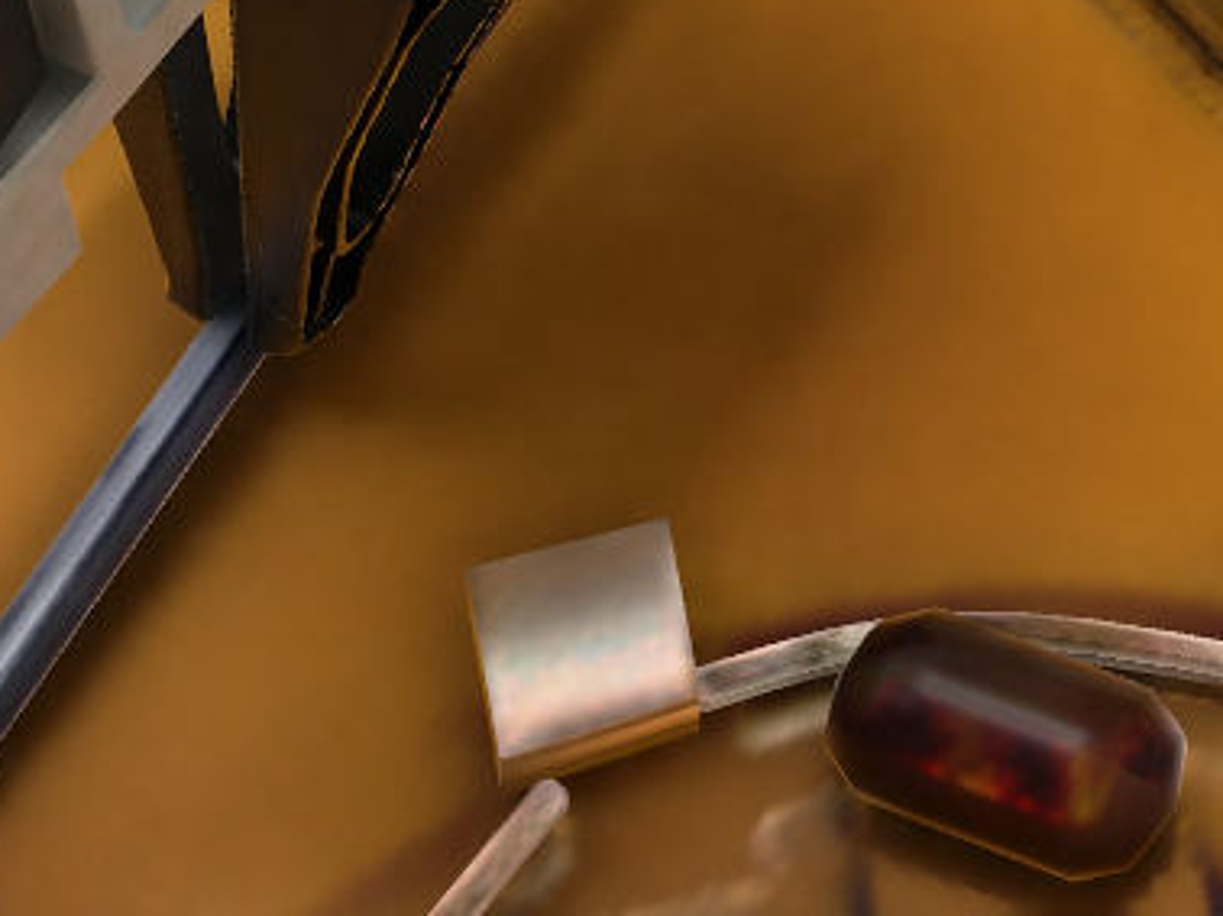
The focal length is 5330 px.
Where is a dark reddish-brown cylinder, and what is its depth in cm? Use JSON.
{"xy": [1001, 700], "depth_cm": 51.4}
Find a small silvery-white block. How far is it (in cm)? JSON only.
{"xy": [571, 678], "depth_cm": 53.0}
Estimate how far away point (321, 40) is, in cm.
50.2
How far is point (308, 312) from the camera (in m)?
0.558
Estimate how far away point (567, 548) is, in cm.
53.7
